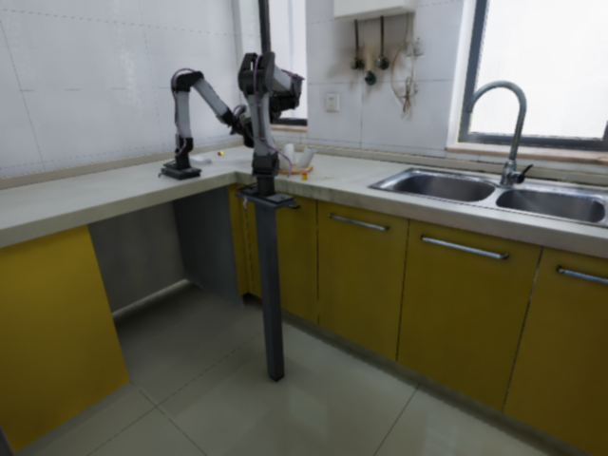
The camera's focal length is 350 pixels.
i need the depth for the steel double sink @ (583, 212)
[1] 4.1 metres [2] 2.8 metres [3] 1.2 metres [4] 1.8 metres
3
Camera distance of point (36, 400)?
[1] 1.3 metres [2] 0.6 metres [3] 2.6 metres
1
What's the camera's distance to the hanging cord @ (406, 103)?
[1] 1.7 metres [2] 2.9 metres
1
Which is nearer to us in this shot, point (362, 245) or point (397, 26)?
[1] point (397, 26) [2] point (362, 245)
2
